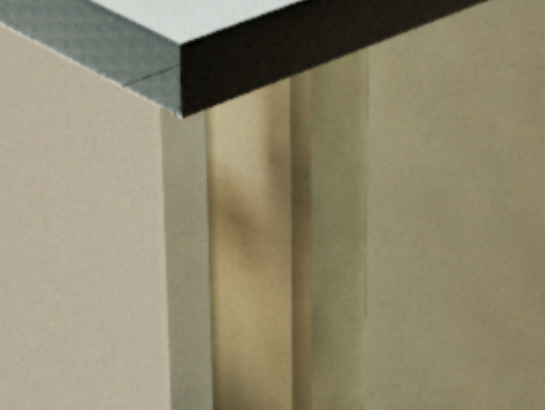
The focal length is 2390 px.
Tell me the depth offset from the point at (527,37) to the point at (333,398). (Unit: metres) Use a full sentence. The depth gap between the point at (527,37) and the farther point at (333,398) is 0.27 metres.
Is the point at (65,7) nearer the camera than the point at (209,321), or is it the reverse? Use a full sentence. In the comparison between the point at (65,7) and the point at (209,321), the closer to the camera is the point at (65,7).
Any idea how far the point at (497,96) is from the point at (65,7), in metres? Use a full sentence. In the real scene, the point at (497,96) and the point at (65,7) are separated by 0.86 metres, point to point.
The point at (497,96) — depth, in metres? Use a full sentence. The point at (497,96) lies at roughly 1.76 metres from the camera.
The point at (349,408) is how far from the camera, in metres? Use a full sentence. The photo places the point at (349,408) at a depth of 2.00 metres.
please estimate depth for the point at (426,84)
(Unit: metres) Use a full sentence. In camera coordinates, the point at (426,84) has a depth of 1.82 metres.
